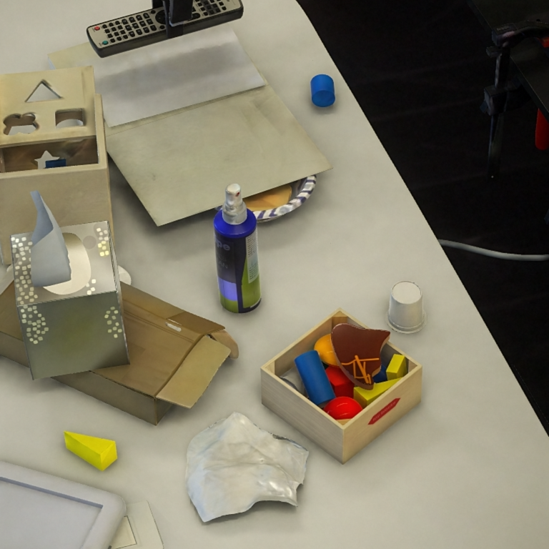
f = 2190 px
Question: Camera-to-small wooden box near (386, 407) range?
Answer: About 247 cm.

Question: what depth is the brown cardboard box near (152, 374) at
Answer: About 249 cm.

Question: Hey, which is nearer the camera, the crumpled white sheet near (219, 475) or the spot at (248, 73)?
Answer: The crumpled white sheet near (219, 475).

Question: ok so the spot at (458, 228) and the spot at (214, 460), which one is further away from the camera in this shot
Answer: The spot at (458, 228).

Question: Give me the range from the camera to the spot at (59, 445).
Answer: About 249 cm.

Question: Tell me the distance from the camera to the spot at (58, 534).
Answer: About 239 cm.

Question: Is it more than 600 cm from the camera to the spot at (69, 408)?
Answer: No.

